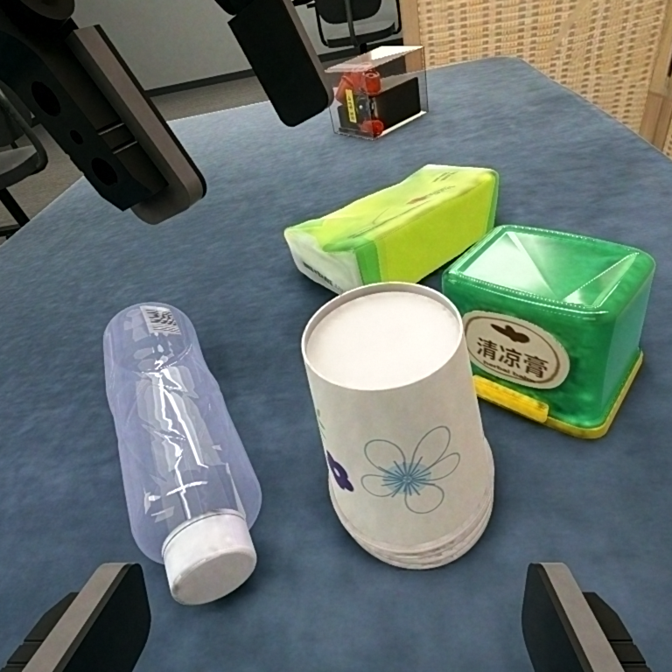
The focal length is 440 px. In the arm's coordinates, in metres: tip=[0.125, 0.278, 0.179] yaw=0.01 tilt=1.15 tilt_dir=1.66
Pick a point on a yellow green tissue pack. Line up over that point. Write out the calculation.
Yellow green tissue pack: pixel (443, 228)
Going straight down, the gripper lands at: (388, 662)
Offset right in the picture ≈ 0.053 m
Offset up in the picture ≈ 0.246 m
Picture right, in the arm's axes = (cos(yaw), sin(yaw)) = (cos(0.01), sin(0.01)) = (1.000, 0.010)
Picture up, in the arm's axes = (-sin(yaw), cos(yaw)) = (-0.010, 1.000)
Move = offset right × picture right + offset up × picture up = 0.053 × (1.000, 0.010) + 0.246 × (-0.010, 1.000) = (0.051, 0.247) m
New position = tip + move = (0.125, 0.278) + (0.051, 0.247) = (0.176, 0.525) m
Length of the move = √(0.051² + 0.247²) = 0.252 m
Lined up already (within 0.02 m)? 0.252 ≥ 0.02, so no
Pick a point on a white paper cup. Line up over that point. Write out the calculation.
White paper cup: pixel (447, 555)
Going straight down, the gripper lands at: (388, 662)
Offset right in the picture ≈ 0.026 m
Offset up in the picture ≈ 0.033 m
Picture right, in the arm's axes = (cos(yaw), sin(yaw)) = (cos(0.01), sin(0.01)) = (1.000, 0.010)
Picture up, in the arm's axes = (-sin(yaw), cos(yaw)) = (-0.010, 1.000)
Move = offset right × picture right + offset up × picture up = 0.026 × (1.000, 0.010) + 0.033 × (-0.010, 1.000) = (0.026, 0.033) m
New position = tip + move = (0.125, 0.278) + (0.026, 0.033) = (0.151, 0.311) m
Length of the move = √(0.026² + 0.033²) = 0.042 m
Lined up already (within 0.02 m)? 0.042 ≥ 0.02, so no
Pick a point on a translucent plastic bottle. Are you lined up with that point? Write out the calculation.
Translucent plastic bottle: pixel (145, 399)
Going straight down, the gripper lands at: (388, 662)
Offset right in the picture ≈ -0.106 m
Offset up in the picture ≈ 0.096 m
Picture right, in the arm's axes = (cos(yaw), sin(yaw)) = (cos(0.01), sin(0.01)) = (1.000, 0.010)
Picture up, in the arm's axes = (-sin(yaw), cos(yaw)) = (-0.010, 1.000)
Move = offset right × picture right + offset up × picture up = -0.106 × (1.000, 0.010) + 0.096 × (-0.010, 1.000) = (-0.107, 0.095) m
New position = tip + move = (0.125, 0.278) + (-0.107, 0.095) = (0.018, 0.373) m
Length of the move = √((-0.107)² + 0.095²) = 0.143 m
Lined up (within 0.02 m)? 0.143 ≥ 0.02, so no
